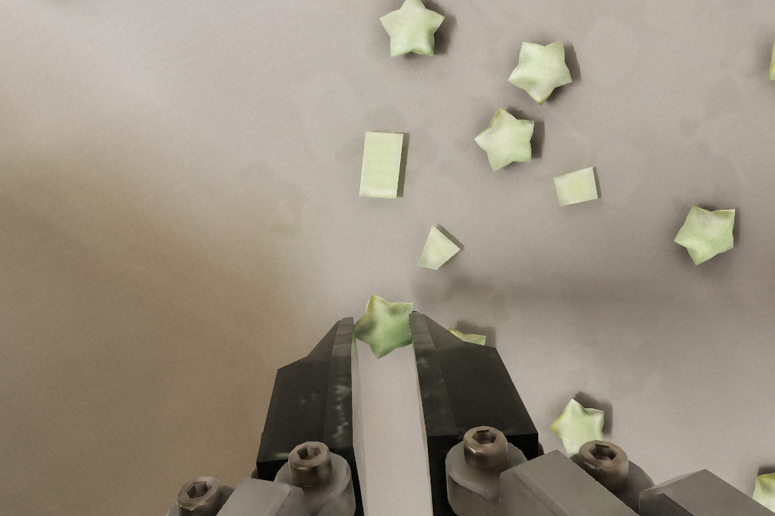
Forward gap along the approach axis between gripper tips and the paper offcut at (575,189), in centimetres? No need to be exact.
About 2 cm.
Right or left: which way to slide the gripper toward the paper offcut at (575,189)?
Right.
To center the gripper's aim on the paper offcut at (575,189), which vertical direction in the camera picture?
Up.
